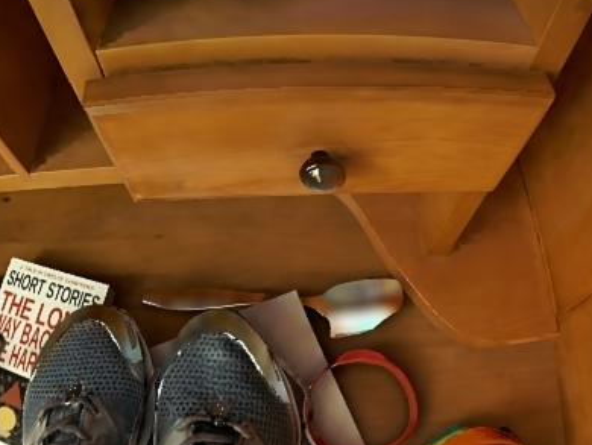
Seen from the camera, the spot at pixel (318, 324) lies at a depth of 38.5 cm.
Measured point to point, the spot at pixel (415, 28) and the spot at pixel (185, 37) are 9.6 cm apart.
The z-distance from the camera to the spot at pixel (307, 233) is 42.3 cm.
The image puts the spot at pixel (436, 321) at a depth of 37.7 cm.
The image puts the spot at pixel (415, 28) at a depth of 19.1 cm.
